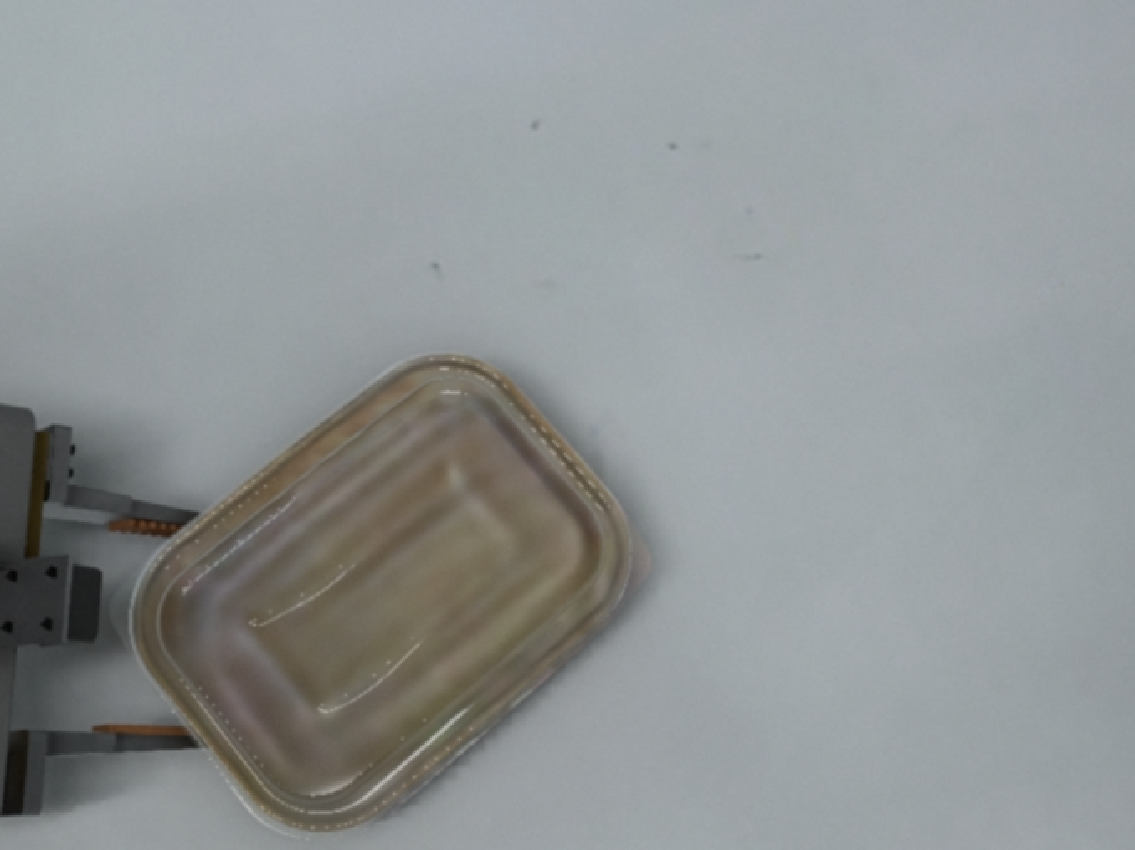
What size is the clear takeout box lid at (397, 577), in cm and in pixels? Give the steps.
Physical size ≈ 16.8 cm
Edge pixels: (196, 745), (564, 438)
Size in the image = √((564 - 196)² + (745 - 438)²) = 479 px
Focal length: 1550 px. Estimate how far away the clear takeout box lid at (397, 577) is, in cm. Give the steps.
Depth = focal length × physical size / size in the image = 1550 × 16.8 / 479 = 54.4 cm
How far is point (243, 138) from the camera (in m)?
0.633
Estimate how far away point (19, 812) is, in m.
0.492
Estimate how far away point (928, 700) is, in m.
0.597
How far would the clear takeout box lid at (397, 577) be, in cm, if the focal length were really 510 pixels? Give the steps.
Depth = focal length × physical size / size in the image = 510 × 16.8 / 479 = 17.9 cm
